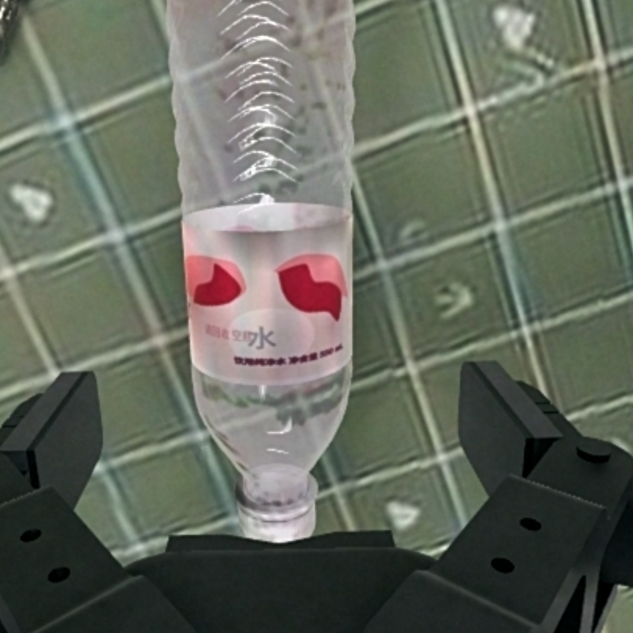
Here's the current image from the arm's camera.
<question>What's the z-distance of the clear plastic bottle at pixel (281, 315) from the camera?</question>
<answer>Roughly 19.5 centimeters</answer>
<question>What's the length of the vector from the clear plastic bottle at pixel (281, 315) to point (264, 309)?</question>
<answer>Roughly 0.6 centimeters</answer>
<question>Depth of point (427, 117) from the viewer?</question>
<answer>Roughly 23.7 centimeters</answer>
